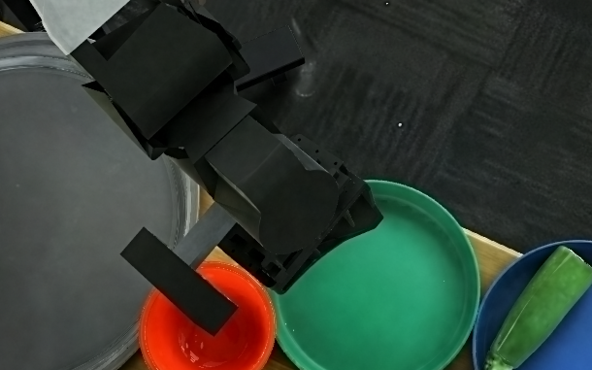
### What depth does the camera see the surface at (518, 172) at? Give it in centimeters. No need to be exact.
160 cm

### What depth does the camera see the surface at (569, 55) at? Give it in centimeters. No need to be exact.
165 cm

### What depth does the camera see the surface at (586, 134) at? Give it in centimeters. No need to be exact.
161 cm

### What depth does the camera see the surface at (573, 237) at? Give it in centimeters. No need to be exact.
157 cm

